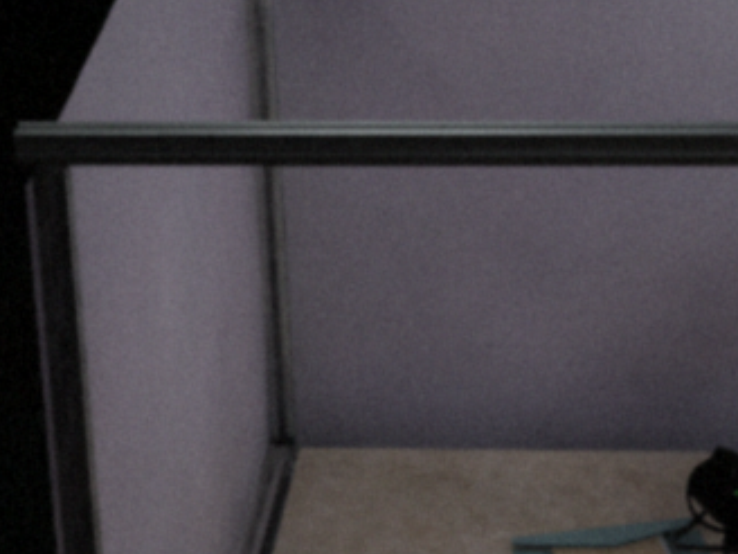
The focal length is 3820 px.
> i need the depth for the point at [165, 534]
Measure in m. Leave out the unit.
3.96
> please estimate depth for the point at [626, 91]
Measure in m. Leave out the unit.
4.51
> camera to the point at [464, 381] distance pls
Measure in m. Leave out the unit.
4.69
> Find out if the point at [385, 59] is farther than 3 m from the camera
Yes
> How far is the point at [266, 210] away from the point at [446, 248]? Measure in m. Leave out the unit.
0.22
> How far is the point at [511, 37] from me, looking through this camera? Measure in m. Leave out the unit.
4.50
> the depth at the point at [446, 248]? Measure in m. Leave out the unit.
4.62
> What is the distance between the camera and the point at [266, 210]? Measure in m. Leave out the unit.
4.59
